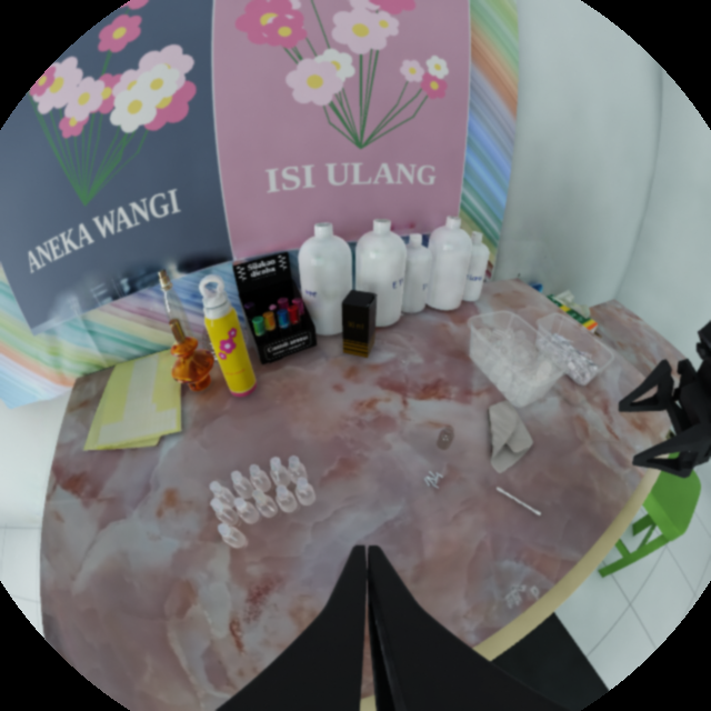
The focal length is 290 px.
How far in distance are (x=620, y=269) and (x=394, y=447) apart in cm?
179.9

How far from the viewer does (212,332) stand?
1.160ft

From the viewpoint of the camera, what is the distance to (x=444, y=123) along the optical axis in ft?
1.451

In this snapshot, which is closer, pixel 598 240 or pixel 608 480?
pixel 608 480

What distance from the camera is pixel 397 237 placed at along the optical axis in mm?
495

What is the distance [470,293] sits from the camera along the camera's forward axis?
657 millimetres

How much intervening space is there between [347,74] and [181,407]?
635 mm

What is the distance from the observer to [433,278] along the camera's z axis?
600 mm

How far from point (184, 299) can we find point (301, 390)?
29.5 centimetres

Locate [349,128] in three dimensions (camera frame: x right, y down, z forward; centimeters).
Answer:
(-1.1, -40.1, 40.3)

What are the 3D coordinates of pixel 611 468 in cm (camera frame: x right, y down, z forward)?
(40.4, 17.8, 30.7)

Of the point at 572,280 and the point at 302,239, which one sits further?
the point at 572,280

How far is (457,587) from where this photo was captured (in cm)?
22.6

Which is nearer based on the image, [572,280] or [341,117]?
[341,117]

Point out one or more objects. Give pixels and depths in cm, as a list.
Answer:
- yellow spray bottle (238, 378): 41.0 cm
- black display box (253, 281): 49.9 cm
- green plastic stool (621, 548): 54.9 cm

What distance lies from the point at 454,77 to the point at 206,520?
86.5 centimetres

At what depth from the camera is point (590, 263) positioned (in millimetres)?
959

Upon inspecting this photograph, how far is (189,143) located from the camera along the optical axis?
322 mm
